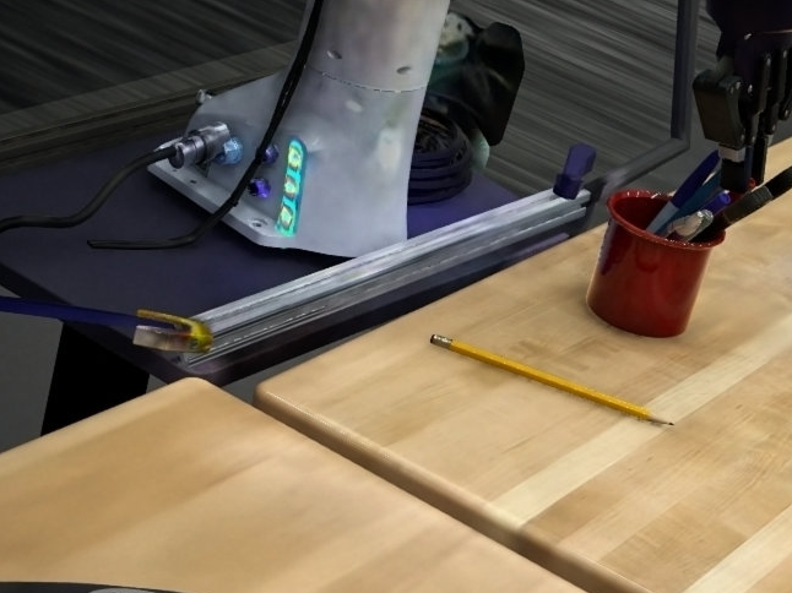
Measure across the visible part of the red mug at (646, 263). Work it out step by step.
Physical span ≈ 7.9 cm
Endpoints: (602, 244), (701, 286)
Apparent span = √((701 - 602)² + (286 - 244)²) = 108 px
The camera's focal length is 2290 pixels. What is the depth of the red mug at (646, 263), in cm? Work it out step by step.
Depth = focal length · physical span / apparent span = 2290 · 7.9 / 108 = 167.5 cm
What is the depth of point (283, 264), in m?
1.838
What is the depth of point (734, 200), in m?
1.654
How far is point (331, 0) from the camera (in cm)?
178.4
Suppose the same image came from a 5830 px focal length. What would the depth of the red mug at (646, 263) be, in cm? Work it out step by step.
Depth = focal length · physical span / apparent span = 5830 · 7.9 / 108 = 426.5 cm
